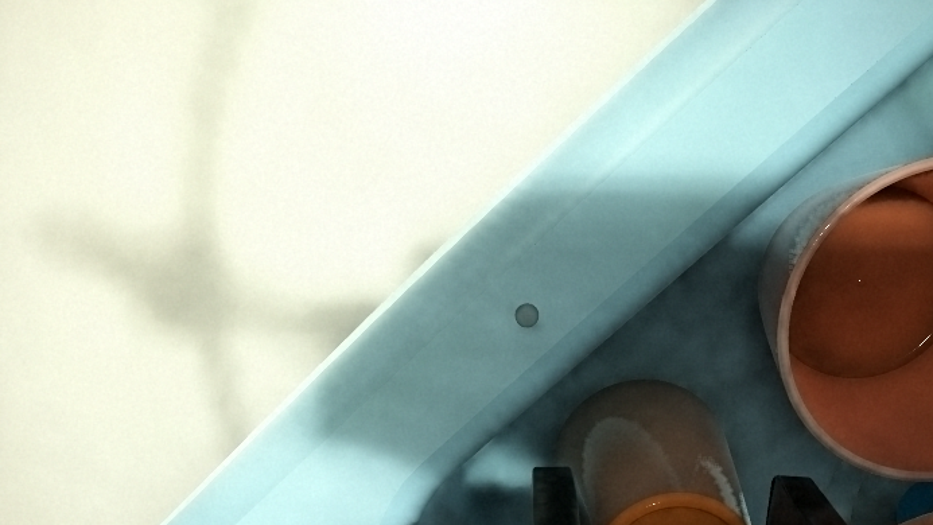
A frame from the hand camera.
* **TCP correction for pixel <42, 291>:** Left 0.157 metres / up 0.028 metres
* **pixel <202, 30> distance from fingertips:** 0.162 metres
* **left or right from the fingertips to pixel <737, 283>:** Right
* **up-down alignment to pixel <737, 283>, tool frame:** Up 0.038 metres
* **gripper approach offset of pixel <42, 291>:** 0.079 metres
